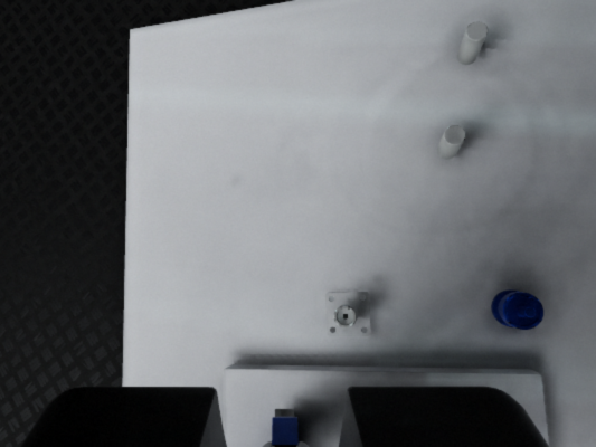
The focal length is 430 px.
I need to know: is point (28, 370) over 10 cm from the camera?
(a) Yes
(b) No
a
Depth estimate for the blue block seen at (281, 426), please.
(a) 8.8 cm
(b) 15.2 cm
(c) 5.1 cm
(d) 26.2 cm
b
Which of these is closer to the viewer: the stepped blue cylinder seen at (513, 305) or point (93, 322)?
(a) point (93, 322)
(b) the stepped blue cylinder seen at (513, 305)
b
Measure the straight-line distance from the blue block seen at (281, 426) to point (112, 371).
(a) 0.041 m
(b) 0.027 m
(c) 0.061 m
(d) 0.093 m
d
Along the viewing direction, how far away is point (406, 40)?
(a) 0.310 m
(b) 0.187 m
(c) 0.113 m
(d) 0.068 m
b
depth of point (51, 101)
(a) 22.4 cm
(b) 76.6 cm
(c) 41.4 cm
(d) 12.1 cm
a
